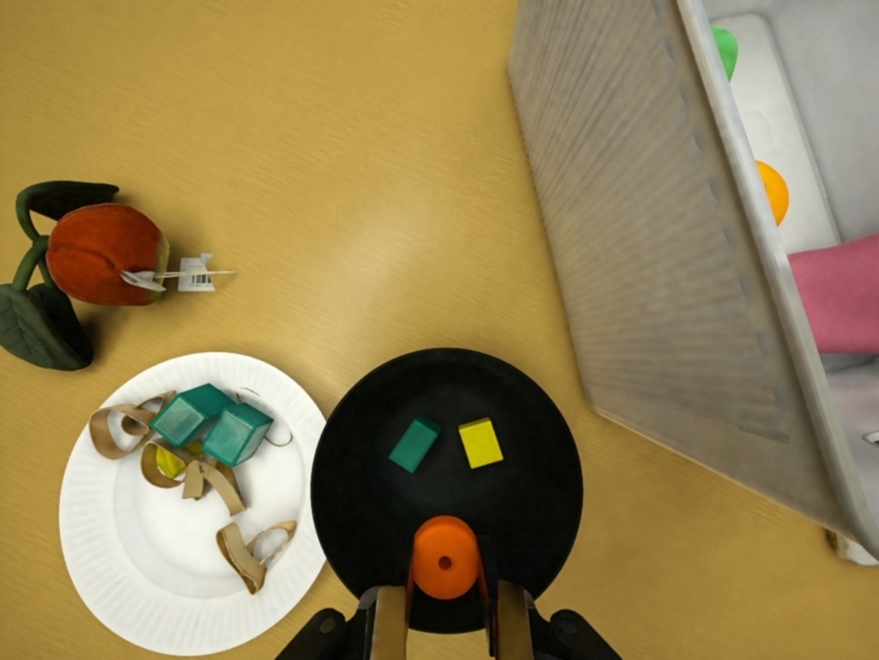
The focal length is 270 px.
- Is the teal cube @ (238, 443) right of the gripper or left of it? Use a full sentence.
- Relative to the end effector, the teal cube @ (238, 443) falls on the left.
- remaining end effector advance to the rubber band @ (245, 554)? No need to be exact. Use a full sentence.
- Along the gripper's pointing direction, the rubber band @ (245, 554) lies ahead of the fingertips by 0.07 meters.
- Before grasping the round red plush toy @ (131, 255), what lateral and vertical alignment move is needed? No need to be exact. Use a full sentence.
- To point right at the round red plush toy, I need to shift 0.23 meters to the left and 0.18 meters up.
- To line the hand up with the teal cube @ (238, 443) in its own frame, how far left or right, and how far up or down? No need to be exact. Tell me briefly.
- It's 0.16 meters to the left and 0.04 meters up.
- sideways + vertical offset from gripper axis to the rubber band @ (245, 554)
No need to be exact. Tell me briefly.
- Go 0.16 meters to the left and 0.05 meters down.
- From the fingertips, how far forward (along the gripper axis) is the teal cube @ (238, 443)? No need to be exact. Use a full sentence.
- The teal cube @ (238, 443) lies ahead of the gripper tips, along the gripper axis, by 0.06 meters.
